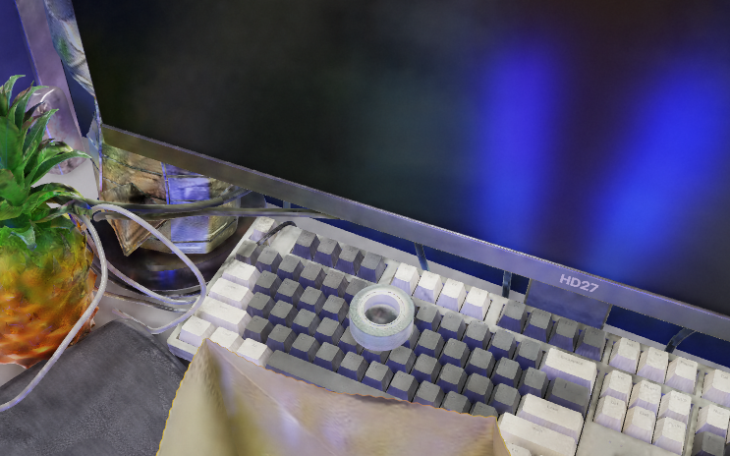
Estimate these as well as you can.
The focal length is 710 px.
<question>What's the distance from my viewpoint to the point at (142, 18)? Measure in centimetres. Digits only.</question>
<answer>38</answer>
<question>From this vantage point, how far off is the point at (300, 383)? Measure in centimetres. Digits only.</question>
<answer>20</answer>
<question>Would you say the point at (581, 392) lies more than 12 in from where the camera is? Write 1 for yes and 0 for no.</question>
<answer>1</answer>
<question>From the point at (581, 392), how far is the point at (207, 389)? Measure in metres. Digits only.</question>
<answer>0.32</answer>
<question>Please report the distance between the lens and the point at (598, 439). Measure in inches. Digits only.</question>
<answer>18</answer>
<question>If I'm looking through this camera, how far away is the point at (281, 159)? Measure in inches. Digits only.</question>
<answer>16</answer>
